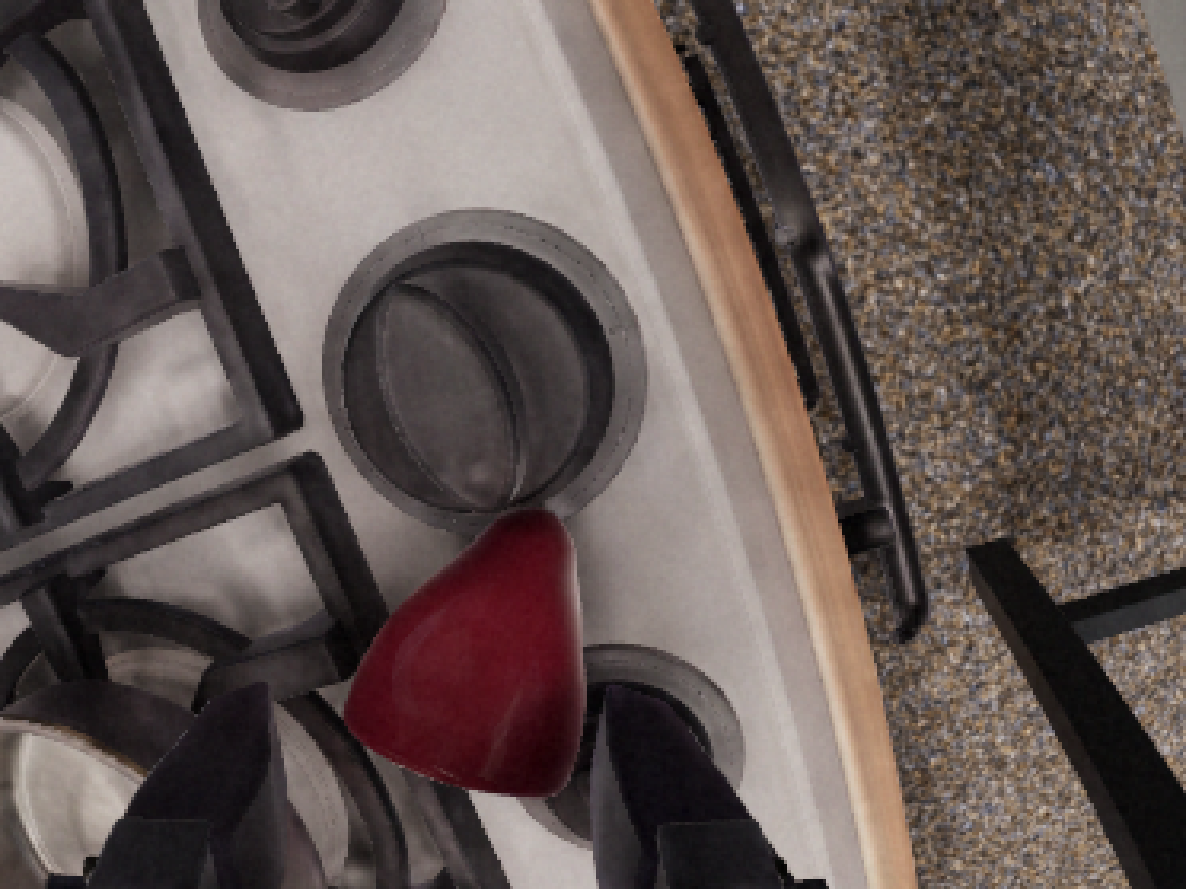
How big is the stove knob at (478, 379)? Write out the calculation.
Physical span ≈ 4.6 cm
Edges: (478, 238), (478, 516)
Span in the image = 516 − 238 = 278 px
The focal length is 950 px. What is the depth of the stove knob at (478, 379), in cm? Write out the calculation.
Depth = focal length × physical span / span in the image = 950 × 4.6 / 278 = 15.7 cm
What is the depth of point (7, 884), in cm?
20.4
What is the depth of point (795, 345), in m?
0.478
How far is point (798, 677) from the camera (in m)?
0.170
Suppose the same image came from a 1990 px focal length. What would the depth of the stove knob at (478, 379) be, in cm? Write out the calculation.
Depth = focal length × physical span / span in the image = 1990 × 4.6 / 278 = 32.9 cm
